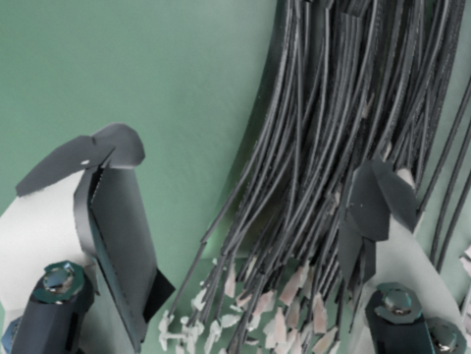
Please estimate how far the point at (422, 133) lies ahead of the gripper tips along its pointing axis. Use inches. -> 4.0 in
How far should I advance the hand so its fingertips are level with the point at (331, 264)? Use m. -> 0.065 m
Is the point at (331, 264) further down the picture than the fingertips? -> yes
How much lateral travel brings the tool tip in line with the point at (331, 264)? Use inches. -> right 2.0 in
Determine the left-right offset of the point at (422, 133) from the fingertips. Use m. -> right 0.094 m
